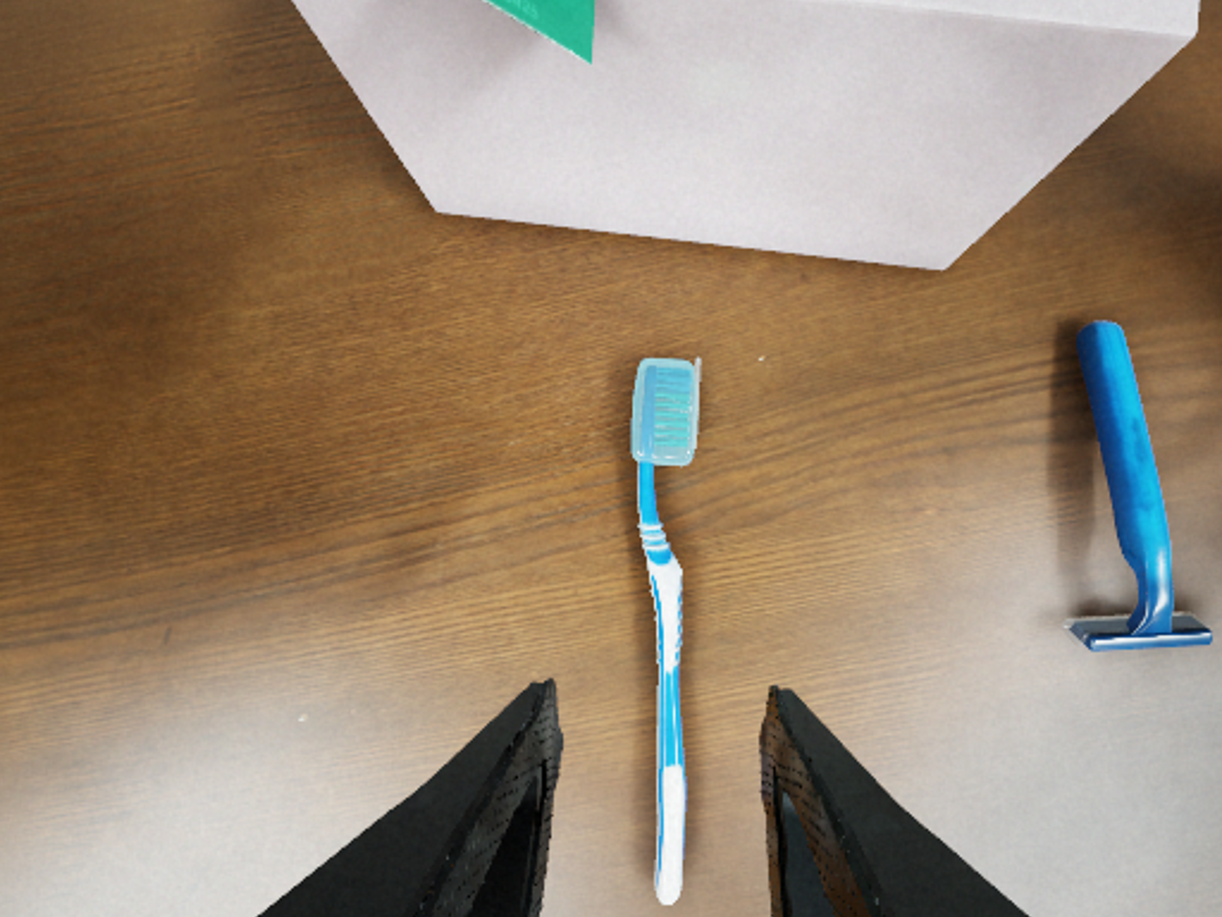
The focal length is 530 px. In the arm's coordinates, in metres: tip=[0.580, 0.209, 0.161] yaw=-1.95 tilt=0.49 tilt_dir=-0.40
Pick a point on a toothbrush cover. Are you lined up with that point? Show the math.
Toothbrush cover: pixel (667, 440)
Spot straight below the gripper: (660, 623)
Gap right in the image ≈ 0.000 m
Gap up in the image ≈ 0.061 m
Image right, in the arm's axes = (cos(yaw), sin(yaw)) = (cos(-1.95), sin(-1.95)) = (-0.370, -0.929)
Image up, in the arm's axes = (-sin(yaw), cos(yaw)) = (0.929, -0.370)
Move = gap right × image right + gap up × image up = 0.000 × (-0.370, -0.929) + 0.061 × (0.929, -0.370) = (0.057, -0.023) m
New position = tip + move = (0.580, 0.209) + (0.057, -0.023) = (0.637, 0.186) m
Length of the move = √(0.057² + (-0.023)²) = 0.061 m
Lined up (within 0.02 m)? 0.061 ≥ 0.02, so no
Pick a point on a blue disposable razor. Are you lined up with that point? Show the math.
Blue disposable razor: pixel (1127, 512)
Spot straight below the gripper: (660, 623)
Gap right in the image ≈ 0.153 m
Gap up in the image ≈ 0.040 m
Image right, in the arm's axes = (cos(yaw), sin(yaw)) = (cos(-1.95), sin(-1.95)) = (-0.370, -0.929)
Image up, in the arm's axes = (-sin(yaw), cos(yaw)) = (0.929, -0.370)
Move = gap right × image right + gap up × image up = 0.153 × (-0.370, -0.929) + 0.040 × (0.929, -0.370) = (-0.019, -0.157) m
New position = tip + move = (0.580, 0.209) + (-0.019, -0.157) = (0.561, 0.052) m
Length of the move = √((-0.019)² + (-0.157)²) = 0.158 m
Lined up (within 0.02 m)? 0.158 ≥ 0.02, so no
